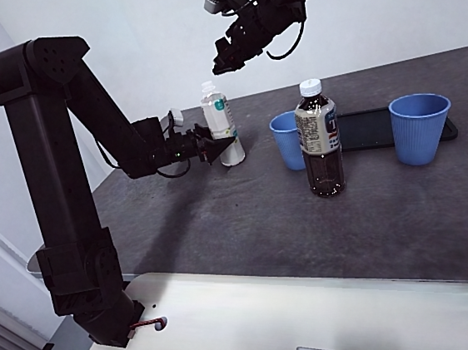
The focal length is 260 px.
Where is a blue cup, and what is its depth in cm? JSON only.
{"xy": [410, 134], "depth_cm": 43.3}
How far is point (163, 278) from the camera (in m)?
0.44
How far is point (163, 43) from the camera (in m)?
1.00
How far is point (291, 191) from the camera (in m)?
0.52
